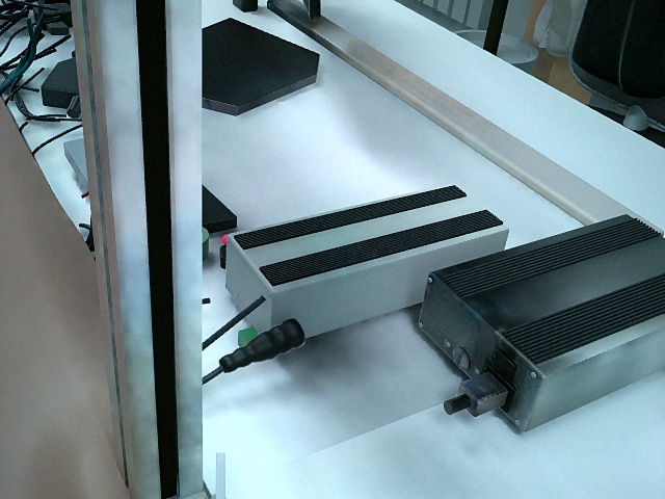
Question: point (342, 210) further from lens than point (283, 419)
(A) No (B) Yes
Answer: (B)

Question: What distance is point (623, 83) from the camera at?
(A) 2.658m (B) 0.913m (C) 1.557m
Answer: (C)

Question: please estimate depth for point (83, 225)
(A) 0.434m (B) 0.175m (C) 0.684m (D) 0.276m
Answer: (C)

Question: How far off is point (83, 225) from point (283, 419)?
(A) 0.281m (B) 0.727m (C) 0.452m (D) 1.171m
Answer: (A)

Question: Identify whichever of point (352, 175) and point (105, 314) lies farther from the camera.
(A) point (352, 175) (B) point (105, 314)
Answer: (A)

